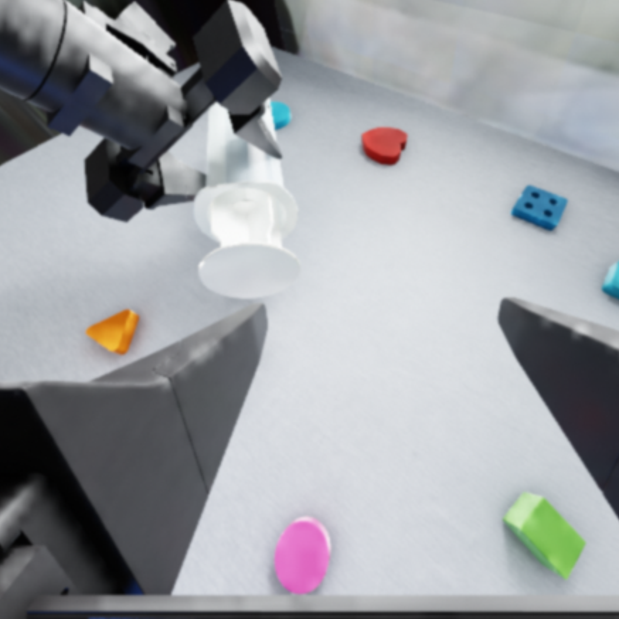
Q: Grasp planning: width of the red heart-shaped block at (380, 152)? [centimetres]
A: 5.7cm
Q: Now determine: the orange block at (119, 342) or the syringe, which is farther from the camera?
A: The orange block
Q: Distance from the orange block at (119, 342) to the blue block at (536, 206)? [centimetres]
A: 44.3cm
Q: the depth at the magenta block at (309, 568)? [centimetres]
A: 18.2cm
